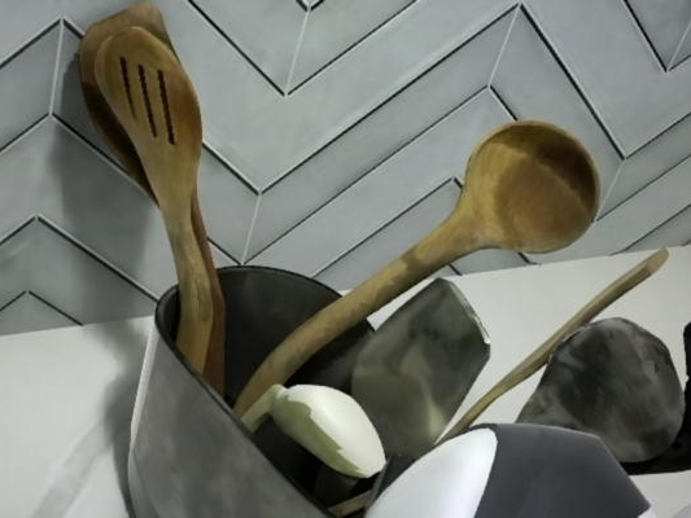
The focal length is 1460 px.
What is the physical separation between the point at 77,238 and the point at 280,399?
0.24 meters

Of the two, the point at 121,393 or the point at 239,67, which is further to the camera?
the point at 121,393

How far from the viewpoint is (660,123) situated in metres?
1.08

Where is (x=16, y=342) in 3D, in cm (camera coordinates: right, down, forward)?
(-21.7, 5.5, 96.2)

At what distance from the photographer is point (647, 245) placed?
1189 millimetres

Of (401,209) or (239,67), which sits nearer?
(239,67)

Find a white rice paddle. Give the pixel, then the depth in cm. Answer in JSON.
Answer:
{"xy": [311, 424], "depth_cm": 71.1}

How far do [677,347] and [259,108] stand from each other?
1.335 feet

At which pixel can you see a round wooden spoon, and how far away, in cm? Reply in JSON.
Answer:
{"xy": [541, 207], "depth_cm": 78.7}

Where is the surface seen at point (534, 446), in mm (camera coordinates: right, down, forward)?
(52, 51, 400)

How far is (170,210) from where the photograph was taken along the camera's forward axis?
0.80 meters

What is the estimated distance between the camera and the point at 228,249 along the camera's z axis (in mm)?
990

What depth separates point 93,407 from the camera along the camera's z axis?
0.94m

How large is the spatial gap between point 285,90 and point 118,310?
0.20 metres

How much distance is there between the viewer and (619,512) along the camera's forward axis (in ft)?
1.29

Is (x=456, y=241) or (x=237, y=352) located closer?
(x=456, y=241)

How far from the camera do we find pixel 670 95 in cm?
105.8

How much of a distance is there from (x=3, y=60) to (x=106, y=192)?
0.13 metres

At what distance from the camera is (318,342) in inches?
32.30

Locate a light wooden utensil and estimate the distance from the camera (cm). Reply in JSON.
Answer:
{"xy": [170, 126], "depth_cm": 76.4}
